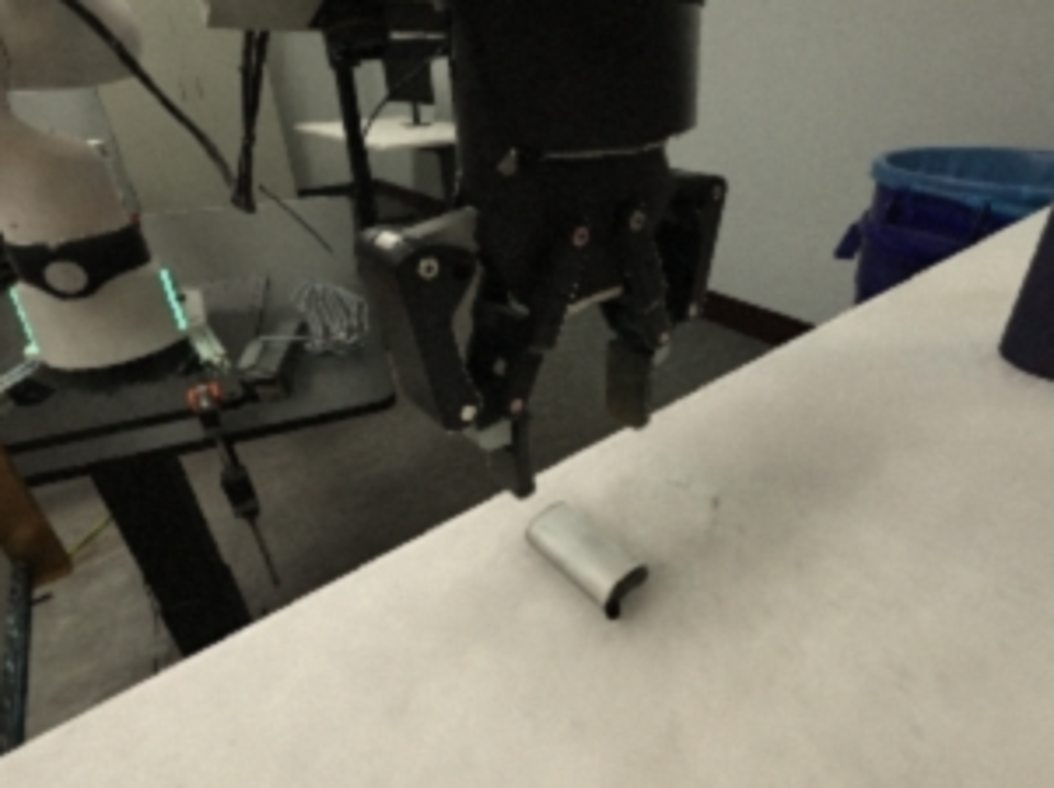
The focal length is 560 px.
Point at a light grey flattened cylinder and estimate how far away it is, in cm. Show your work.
Pixel: (607, 572)
Edge pixels: (542, 511), (629, 594)
Apparent size = √((629 − 542)² + (594 − 511)²) = 120 px
Actual size ≈ 5.3 cm
Depth = focal length × actual size ÷ apparent size = 560 × 5.3 ÷ 120 = 24.7 cm
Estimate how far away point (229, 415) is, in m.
0.609
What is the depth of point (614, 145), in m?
0.143
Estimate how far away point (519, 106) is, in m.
0.138
